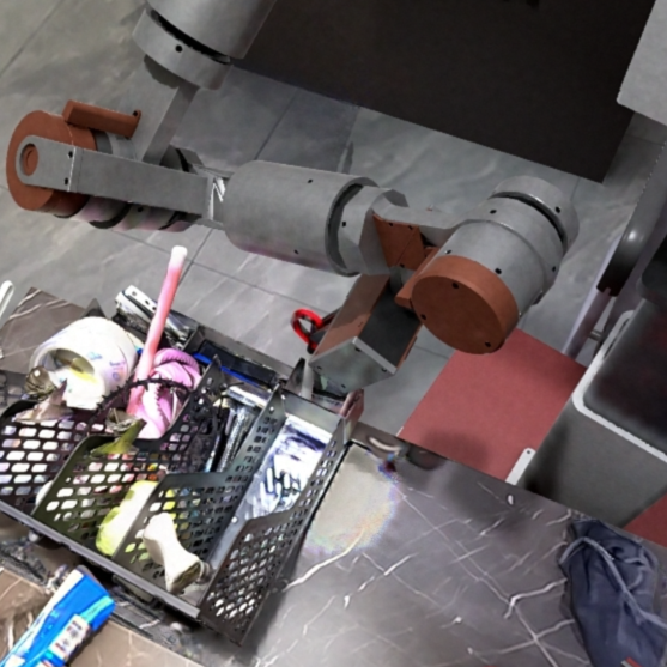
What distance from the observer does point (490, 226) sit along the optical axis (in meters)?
0.479

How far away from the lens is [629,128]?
211.7cm

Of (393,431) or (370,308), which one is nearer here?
(370,308)

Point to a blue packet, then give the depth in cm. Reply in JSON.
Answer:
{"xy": [90, 599], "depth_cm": 54.8}

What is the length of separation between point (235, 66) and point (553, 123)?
2.959 ft

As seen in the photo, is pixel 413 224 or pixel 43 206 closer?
pixel 413 224

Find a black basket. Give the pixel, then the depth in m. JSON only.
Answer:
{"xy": [244, 529], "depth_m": 0.658}

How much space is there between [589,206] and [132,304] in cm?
140.4

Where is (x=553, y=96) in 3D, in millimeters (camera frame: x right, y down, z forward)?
(511, -550, 1858)

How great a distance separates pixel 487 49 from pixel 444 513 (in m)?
1.268

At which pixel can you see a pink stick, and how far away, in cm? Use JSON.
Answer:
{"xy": [167, 297], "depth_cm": 88.1}

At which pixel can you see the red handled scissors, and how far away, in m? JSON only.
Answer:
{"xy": [296, 323], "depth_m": 0.794}

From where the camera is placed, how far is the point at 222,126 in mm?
2154

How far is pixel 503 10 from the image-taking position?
5.621 feet

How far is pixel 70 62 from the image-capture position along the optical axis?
7.453ft

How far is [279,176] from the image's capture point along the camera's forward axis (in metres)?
0.588

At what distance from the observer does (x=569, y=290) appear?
6.243ft

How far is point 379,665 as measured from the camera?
0.838 meters

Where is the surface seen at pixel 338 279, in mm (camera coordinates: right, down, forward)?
(12, -130, 1932)

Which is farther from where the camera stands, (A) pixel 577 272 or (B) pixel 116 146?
(A) pixel 577 272

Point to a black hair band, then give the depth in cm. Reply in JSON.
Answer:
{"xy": [181, 386], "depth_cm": 86.5}

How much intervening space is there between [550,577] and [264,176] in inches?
21.84
